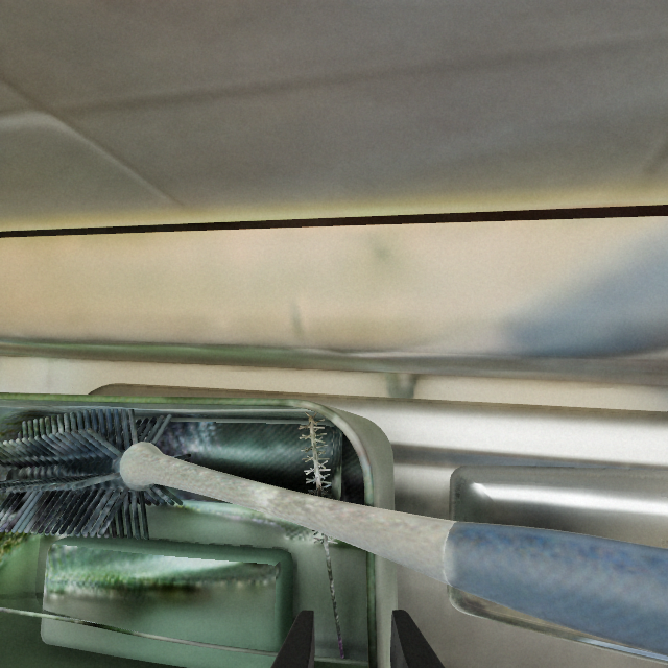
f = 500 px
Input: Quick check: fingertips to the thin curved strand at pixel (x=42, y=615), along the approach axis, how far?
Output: roughly 6.9 centimeters
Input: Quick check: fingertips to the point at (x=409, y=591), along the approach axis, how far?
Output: roughly 7.5 centimeters
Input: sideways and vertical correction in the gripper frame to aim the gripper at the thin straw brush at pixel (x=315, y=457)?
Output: left by 1.0 centimeters, then up by 1.7 centimeters
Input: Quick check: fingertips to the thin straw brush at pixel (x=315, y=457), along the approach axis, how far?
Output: roughly 4.6 centimeters
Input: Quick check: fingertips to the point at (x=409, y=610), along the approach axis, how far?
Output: roughly 7.2 centimeters
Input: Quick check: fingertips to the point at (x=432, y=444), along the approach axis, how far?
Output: roughly 9.2 centimeters
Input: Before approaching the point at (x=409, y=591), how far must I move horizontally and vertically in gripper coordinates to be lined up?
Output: right by 2.6 centimeters, then down by 5.9 centimeters
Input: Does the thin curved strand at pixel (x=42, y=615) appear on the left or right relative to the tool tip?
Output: left
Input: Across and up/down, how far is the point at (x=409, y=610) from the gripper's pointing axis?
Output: right by 2.6 centimeters, then down by 6.6 centimeters
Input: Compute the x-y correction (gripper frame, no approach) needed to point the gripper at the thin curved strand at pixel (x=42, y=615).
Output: left by 11.8 centimeters, then down by 6.5 centimeters
